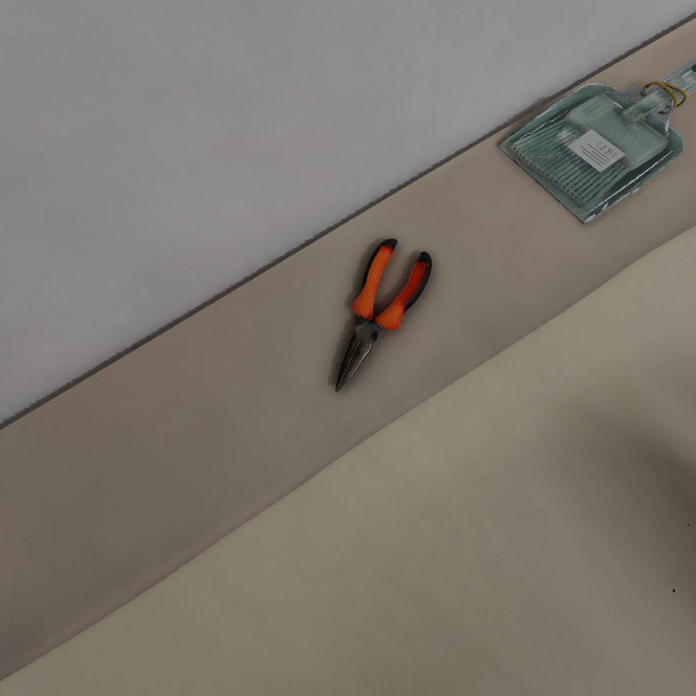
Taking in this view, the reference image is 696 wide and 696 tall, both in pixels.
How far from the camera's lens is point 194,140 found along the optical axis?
167 mm

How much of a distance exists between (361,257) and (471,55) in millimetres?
204

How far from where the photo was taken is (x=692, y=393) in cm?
30.9

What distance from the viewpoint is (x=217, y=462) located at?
32.4 centimetres

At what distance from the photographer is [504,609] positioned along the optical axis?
303mm

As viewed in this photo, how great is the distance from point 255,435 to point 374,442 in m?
0.111

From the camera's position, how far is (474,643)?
30.2 centimetres

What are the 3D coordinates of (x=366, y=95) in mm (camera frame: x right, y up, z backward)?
(13, 196, -205)

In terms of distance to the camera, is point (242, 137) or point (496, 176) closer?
point (242, 137)

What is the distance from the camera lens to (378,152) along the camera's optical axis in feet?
0.910

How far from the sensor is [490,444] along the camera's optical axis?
313 millimetres

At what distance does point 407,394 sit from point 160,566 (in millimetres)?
258

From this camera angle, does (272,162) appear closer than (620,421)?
Yes

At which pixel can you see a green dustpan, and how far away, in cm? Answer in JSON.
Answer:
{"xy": [597, 162], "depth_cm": 30.9}

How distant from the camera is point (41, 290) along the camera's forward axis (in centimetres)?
21.3

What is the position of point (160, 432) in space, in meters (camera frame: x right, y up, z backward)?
(-0.188, -0.071, -0.329)

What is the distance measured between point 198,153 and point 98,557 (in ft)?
1.172

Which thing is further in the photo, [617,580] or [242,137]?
[617,580]
